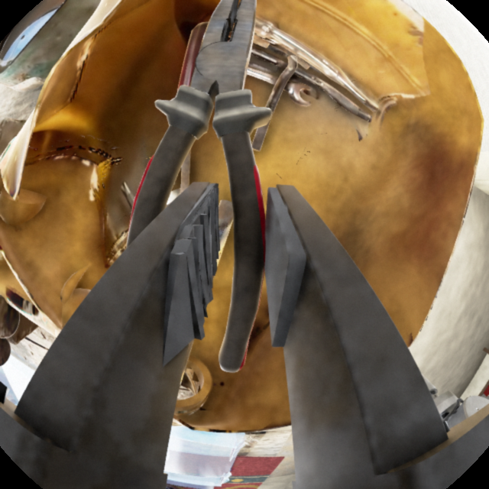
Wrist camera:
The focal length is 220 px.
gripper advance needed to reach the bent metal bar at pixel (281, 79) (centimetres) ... 9.5
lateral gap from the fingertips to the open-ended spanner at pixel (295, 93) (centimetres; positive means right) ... 3.8
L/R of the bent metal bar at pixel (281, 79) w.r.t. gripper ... right
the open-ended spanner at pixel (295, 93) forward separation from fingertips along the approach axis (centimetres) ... 10.0
